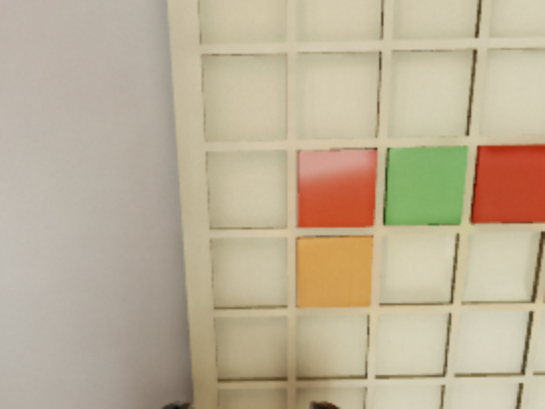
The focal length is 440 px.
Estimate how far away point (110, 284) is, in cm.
15.8
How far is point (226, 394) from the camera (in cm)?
16.6
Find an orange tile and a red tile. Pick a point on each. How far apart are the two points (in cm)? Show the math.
Orange tile: pixel (330, 270), depth ≈ 15.0 cm
Red tile: pixel (496, 186), depth ≈ 14.3 cm
Difference in the image plane ≈ 6.0 cm
Depth difference = 15.0 - 14.3 = 0.7 cm
Straight-line distance = √(difference in the image plane² + depth difference²) = √(6.0² + 0.7²) = 6.0 cm
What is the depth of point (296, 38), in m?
0.135
